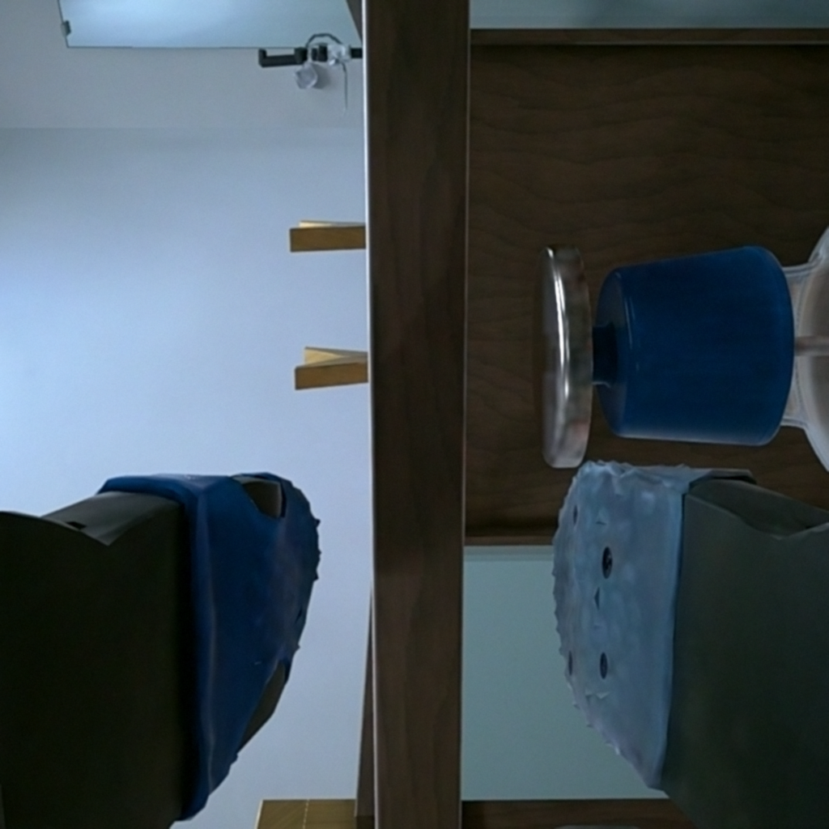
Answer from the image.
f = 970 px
**For alignment with the container seen at column 672, row 321, what lateral step should the arm take, in cm? Just the number. Use signs: + is right.**
4.8

**how far should the hand go to the side and up or down to be in front of the point at column 748, row 129
Use cm. Just the number. Use signs: + is right and up.**
[8.6, 5.0]

**Is the separation between the point at column 704, row 435 and the tool tip below 6 centimeters? Answer yes or no.**
no

**Give me the side offset to the point at column 484, row 414, measured from the fingertips. Use cm. Just the number. Count right as positive.**
1.8

**How far must I push the gripper forward so the fingertips line up with the container seen at column 672, row 321, in cm? Just the number.**
7.4

**From what the wrist cam shows, up or down to be dead-on the container seen at column 672, row 321?**
up

